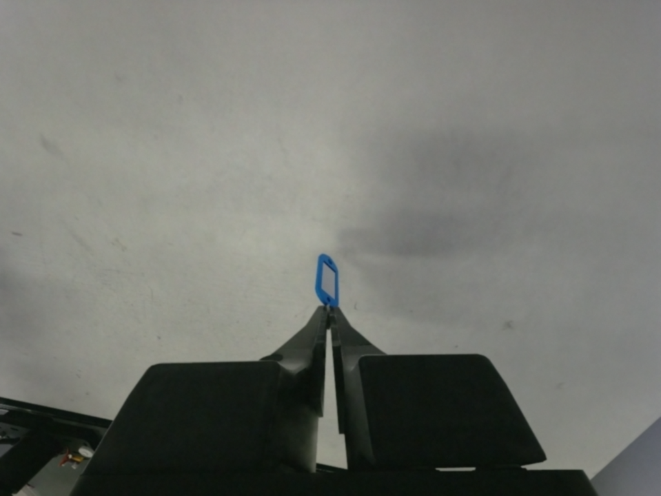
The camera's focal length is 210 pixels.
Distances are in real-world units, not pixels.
Input: Now find how far the point at (13, 382) is from the point at (19, 458). Roughly is fine. Don't use digits.
Output: Twelve centimetres.
Input: how far apart the blue keyring accessory at (325, 265) and the point at (218, 345)
Roughly is fine. Don't use digits.
Output: Twenty centimetres.
Input: Where along the depth axis is the blue keyring accessory at (325, 265), counting from the camera? Roughly is fine. Don't use digits.
Output: Seventeen centimetres.
Input: In this picture, how far from the camera is the point at (305, 457)? Roughly is fine. Don't use digits.
Output: Six centimetres.
Input: Can you measure the point at (628, 58) to the point at (170, 203)? Roughly is fine. Don't use digits.
Output: Thirty-four centimetres.
